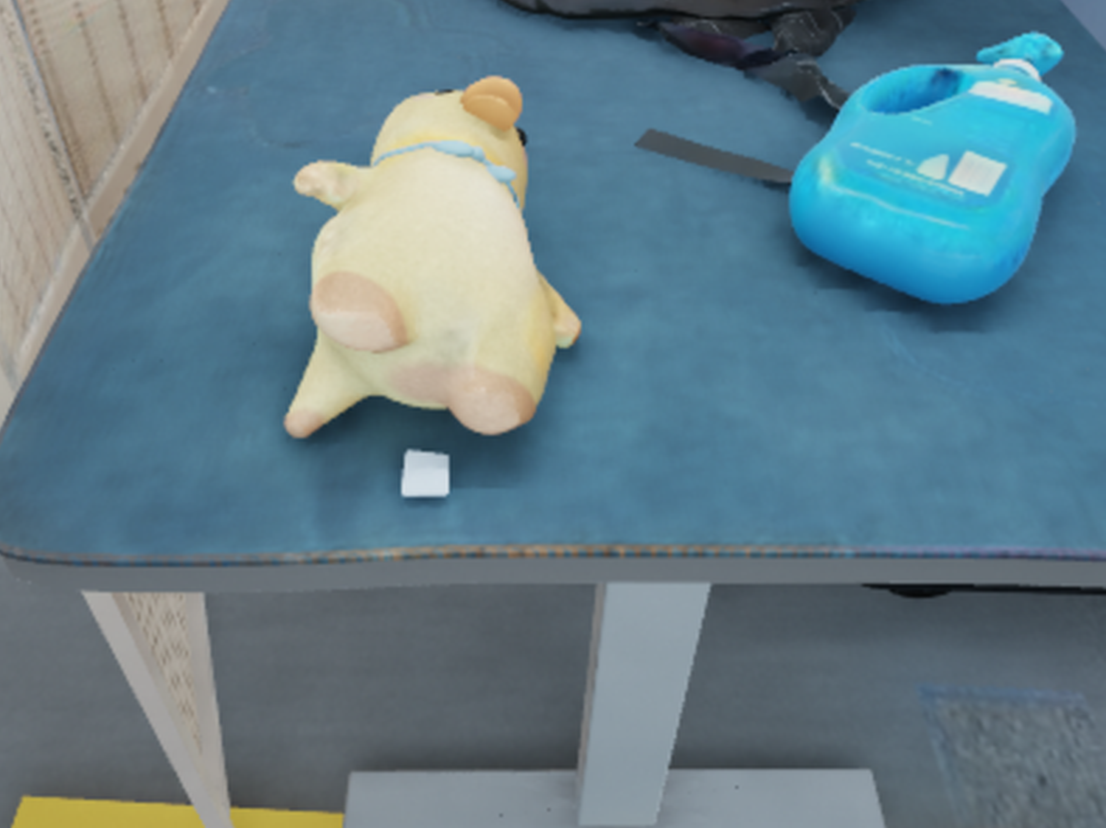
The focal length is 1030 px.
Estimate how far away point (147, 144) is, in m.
1.087
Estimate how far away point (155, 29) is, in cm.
105.6
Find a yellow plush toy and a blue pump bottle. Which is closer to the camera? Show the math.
Yellow plush toy: at (428, 259), depth: about 44.0 cm
Blue pump bottle: at (958, 231), depth: about 54.3 cm
Depths: 44.0 < 54.3
Closer: yellow plush toy
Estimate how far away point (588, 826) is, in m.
1.053
